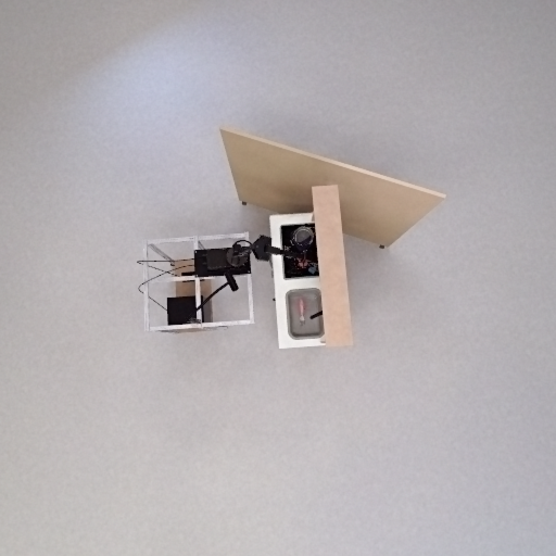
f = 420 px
(1) Is the camera closer to the spot at 263,60 than to the spot at 313,500? Write 1 for yes and 0 for no.
Solution: 0
(2) what is distance of the spot at 190,351 to the camera
Give it in m.
Solution: about 2.71m
(3) What depth would a depth sensor at the camera report for the spot at 506,417, in m?
Solution: about 2.65m
(4) I want to know how far the spot at 506,417 is from the spot at 313,500. Give it in m.
Solution: about 1.31m
(5) How far off is the spot at 478,164 from whoever took this picture, in m?
Solution: about 2.89m
(6) Where along the depth axis is the spot at 215,390, counting from the camera, in m?
Solution: about 2.67m
